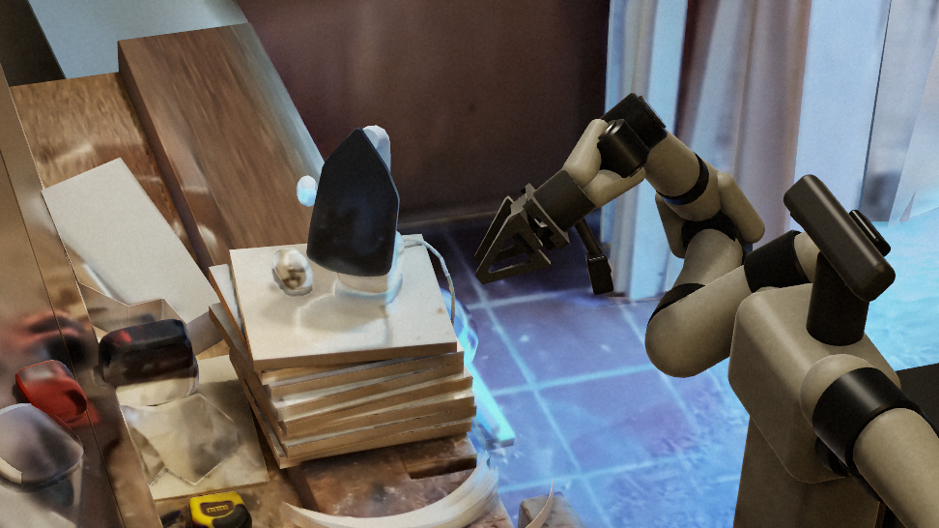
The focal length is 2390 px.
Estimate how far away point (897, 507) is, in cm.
222.4
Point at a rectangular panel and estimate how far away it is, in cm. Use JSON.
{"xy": [223, 287], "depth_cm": 314.4}
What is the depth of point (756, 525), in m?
2.668
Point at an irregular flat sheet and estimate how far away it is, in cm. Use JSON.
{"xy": [193, 443], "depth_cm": 314.8}
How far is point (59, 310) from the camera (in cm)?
331.9
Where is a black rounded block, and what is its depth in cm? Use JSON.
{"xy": [157, 363], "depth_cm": 318.9}
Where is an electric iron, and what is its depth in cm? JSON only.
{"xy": [376, 247], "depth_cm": 300.4}
